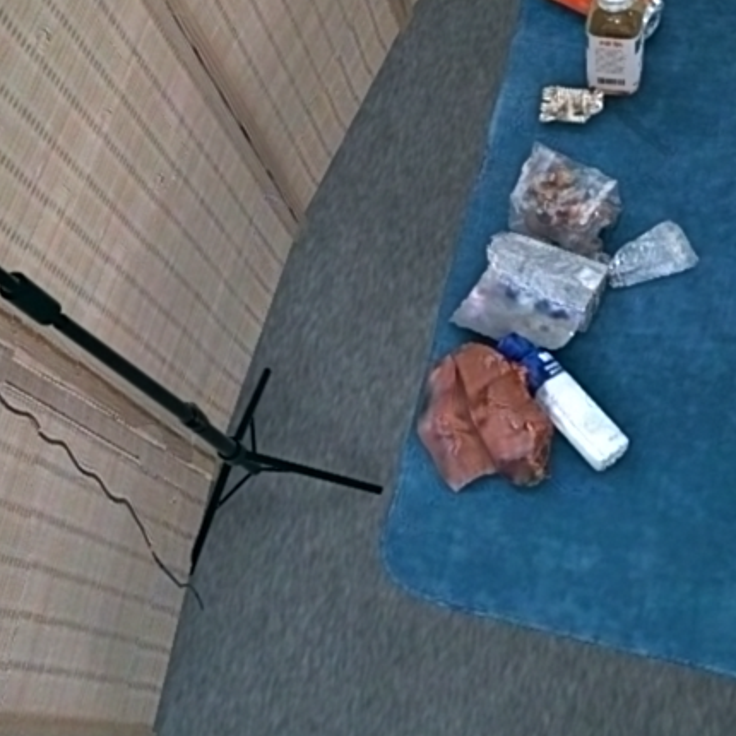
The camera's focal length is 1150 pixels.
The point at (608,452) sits 1.21 m from the camera.
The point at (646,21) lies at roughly 1.34 m from the camera.
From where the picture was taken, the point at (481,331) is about 1.30 m away.
